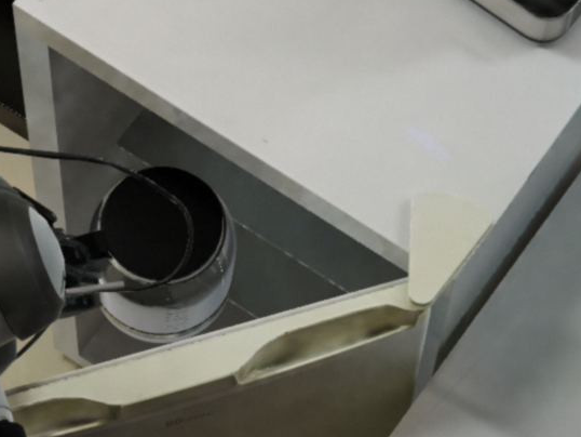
The real-world distance between the point at 25,14 and the point at 565,406 is approximately 0.61 m.
Of the point at 313,276 and the point at 204,74, the more remote from the camera is the point at 313,276.
The straight-line distance between the point at 548,412 and the point at 313,276 is 0.61 m.
